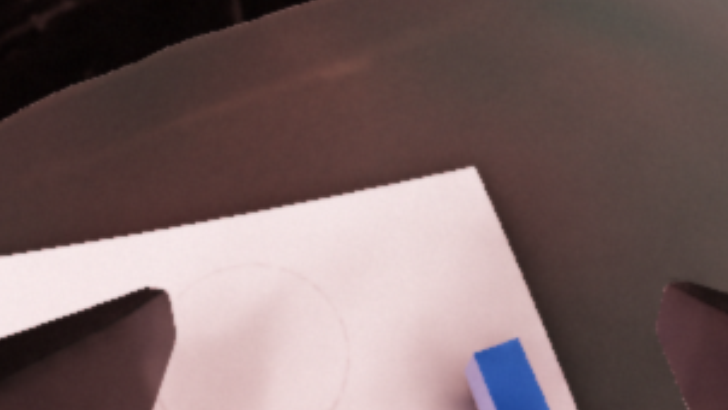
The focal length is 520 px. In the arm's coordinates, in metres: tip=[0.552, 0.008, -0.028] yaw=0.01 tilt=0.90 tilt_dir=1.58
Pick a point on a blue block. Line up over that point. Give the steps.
Blue block: pixel (490, 384)
Where the gripper would land: (411, 404)
Offset right in the image ≈ 0.018 m
Offset up in the image ≈ -0.001 m
Image right, in the arm's axes = (cos(yaw), sin(yaw)) = (cos(0.01), sin(0.01)) = (1.000, 0.010)
Image up, in the arm's axes = (-sin(yaw), cos(yaw)) = (-0.010, 1.000)
Move = offset right × image right + offset up × image up = 0.018 × (1.000, 0.010) + (-0.001) × (-0.010, 1.000) = (0.018, -0.001) m
New position = tip + move = (0.552, 0.008) + (0.018, -0.001) = (0.570, 0.007) m
Distance to move = √(0.018² + (-0.001)²) = 0.018 m
Lined up before moving (within 0.02 m)? 0.018 < 0.02, so yes
